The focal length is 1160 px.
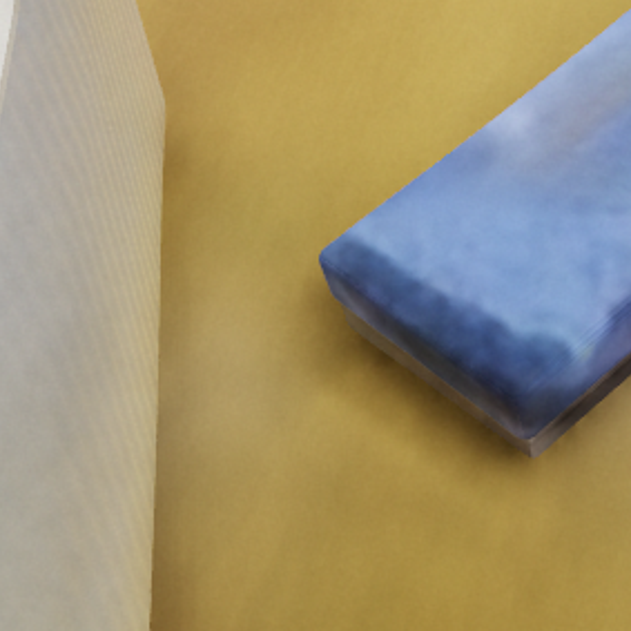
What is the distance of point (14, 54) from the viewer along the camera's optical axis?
0.145m

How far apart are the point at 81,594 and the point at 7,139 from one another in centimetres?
5.8

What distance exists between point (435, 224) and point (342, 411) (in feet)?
0.131

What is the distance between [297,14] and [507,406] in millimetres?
143

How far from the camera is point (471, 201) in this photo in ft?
0.728

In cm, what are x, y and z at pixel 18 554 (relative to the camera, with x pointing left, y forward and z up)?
(3.2, 12.8, -2.5)

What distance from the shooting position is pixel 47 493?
0.454 ft

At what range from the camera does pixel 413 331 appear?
0.210 m

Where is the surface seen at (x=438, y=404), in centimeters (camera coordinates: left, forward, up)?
(-2.3, 22.3, -1.6)

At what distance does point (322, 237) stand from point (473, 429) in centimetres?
5.8

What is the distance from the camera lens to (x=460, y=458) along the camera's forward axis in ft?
0.706

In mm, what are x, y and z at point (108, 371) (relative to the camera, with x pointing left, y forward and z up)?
(31, 176, -8)

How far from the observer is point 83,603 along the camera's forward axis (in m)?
0.152

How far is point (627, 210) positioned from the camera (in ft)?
0.709

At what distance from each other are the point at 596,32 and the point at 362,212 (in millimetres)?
76

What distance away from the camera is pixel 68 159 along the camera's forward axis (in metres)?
0.162

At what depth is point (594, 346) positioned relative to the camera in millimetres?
205
